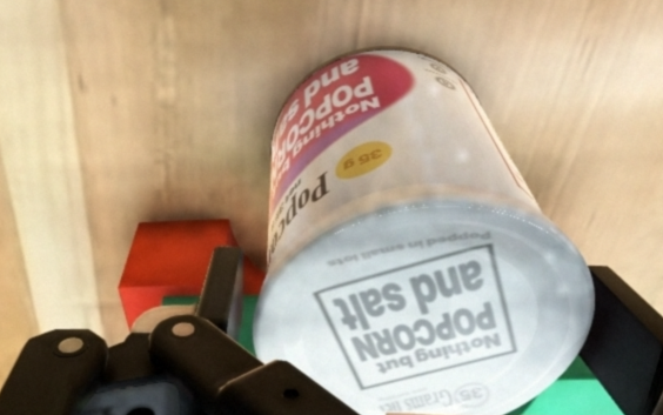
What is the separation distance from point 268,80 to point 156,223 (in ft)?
0.233

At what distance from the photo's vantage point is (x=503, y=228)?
0.126 meters

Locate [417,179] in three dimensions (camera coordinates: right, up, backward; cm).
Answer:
(1.8, 0.6, -13.2)

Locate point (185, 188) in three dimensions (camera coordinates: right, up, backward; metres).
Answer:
(-0.053, 0.007, -0.221)

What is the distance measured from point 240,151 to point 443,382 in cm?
10.5

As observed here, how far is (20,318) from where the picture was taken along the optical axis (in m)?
0.253

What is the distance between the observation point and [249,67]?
7.73 inches

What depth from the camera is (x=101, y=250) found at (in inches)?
9.25

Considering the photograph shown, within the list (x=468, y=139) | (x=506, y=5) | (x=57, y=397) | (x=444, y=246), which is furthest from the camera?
(x=506, y=5)

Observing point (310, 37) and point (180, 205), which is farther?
point (180, 205)

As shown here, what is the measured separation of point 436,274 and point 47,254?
167mm

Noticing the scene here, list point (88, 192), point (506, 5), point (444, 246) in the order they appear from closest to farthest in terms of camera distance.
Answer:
point (444, 246)
point (506, 5)
point (88, 192)

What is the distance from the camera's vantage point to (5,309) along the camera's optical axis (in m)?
0.249

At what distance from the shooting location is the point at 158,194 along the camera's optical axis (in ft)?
0.727

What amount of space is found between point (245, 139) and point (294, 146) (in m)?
0.045

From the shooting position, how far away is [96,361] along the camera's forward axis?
9.9 cm

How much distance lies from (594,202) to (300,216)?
0.143m

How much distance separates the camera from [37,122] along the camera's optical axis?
202 millimetres

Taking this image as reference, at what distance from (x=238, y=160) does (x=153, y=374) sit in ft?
0.394

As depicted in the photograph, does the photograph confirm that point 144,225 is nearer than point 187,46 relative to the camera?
No

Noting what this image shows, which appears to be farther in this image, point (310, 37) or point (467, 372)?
point (310, 37)

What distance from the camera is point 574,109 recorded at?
8.39 inches

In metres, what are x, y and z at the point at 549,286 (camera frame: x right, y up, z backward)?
(0.048, -0.017, -0.137)
